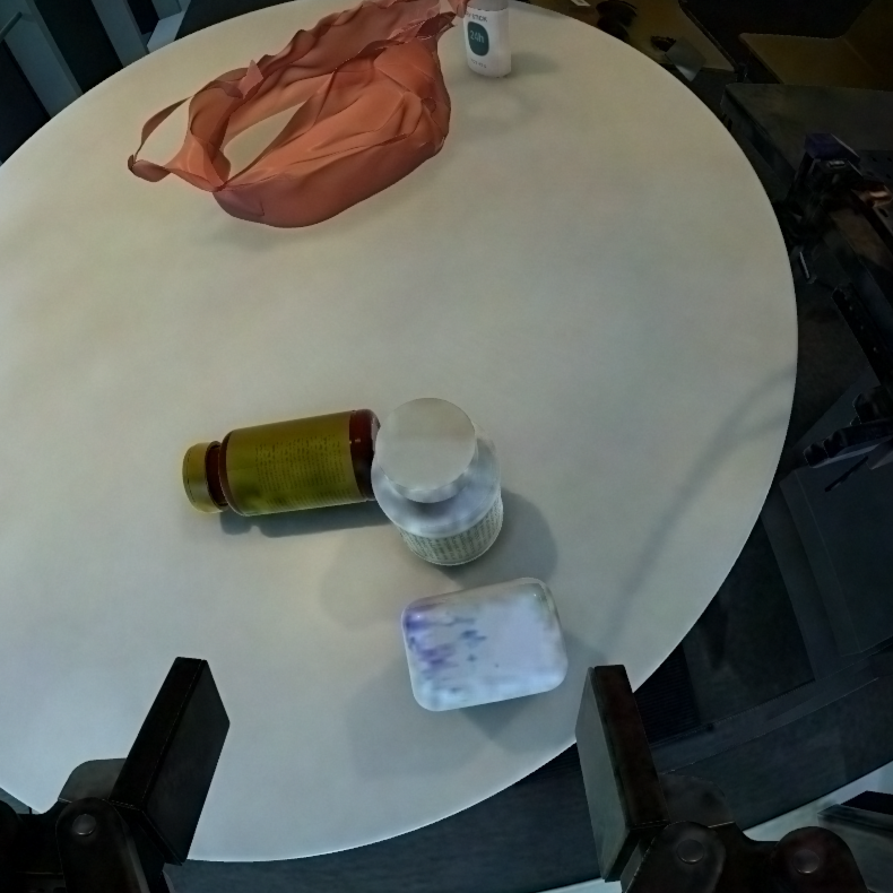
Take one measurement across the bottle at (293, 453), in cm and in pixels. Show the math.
True size ≈ 4.7 cm
Endpoints: (289, 420), (301, 509)
Apparent size = √((301 − 289)² + (509 − 420)²) = 90 px
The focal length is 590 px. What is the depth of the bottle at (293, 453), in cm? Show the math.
Depth = focal length × true size ÷ apparent size = 590 × 4.7 ÷ 90 = 30.8 cm
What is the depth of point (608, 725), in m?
0.093
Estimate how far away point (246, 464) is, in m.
0.289
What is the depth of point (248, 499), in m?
0.294
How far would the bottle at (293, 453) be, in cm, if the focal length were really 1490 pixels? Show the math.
Depth = focal length × true size ÷ apparent size = 1490 × 4.7 ÷ 90 = 77.8 cm
